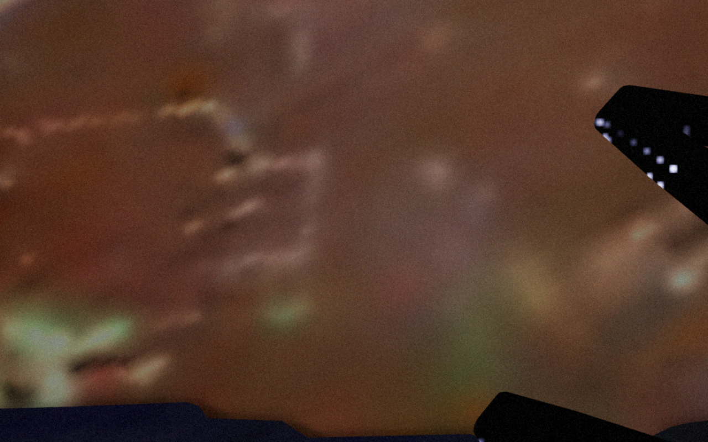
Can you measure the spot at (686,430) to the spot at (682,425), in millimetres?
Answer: About 2 mm.
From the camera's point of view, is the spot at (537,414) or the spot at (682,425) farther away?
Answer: The spot at (682,425).
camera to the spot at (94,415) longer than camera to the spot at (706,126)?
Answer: Yes.
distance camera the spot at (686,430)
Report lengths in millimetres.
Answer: About 631 mm.
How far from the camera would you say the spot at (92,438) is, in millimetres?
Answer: About 643 mm.
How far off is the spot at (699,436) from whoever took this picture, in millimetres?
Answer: About 628 mm.
